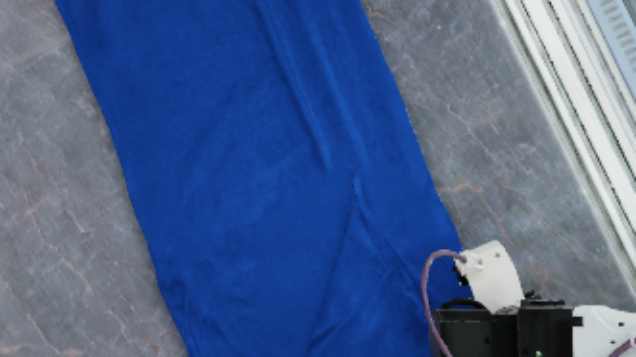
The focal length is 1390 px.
Query: What distance separates the surface at (x=225, y=71) from the camera? Round it. Reply in plain English.
Result: The surface at (x=225, y=71) sits about 5 ft away.
Query: Estimate the distance that separates the surface at (x=260, y=83) and the surface at (x=229, y=315). Round it. Reply in plain English.
Result: Approximately 1 ft.
Query: Does the surface at (x=229, y=315) lie beyond 9 ft of the camera?
Result: no
Query: Estimate the camera's range to the surface at (x=337, y=4). Round it. Reply in plain English.
Result: It's roughly 5 ft from the lens.
Query: How far does the camera sit from the surface at (x=133, y=87)? Round it. Reply in plain English.
Result: Roughly 5 ft from the viewpoint.
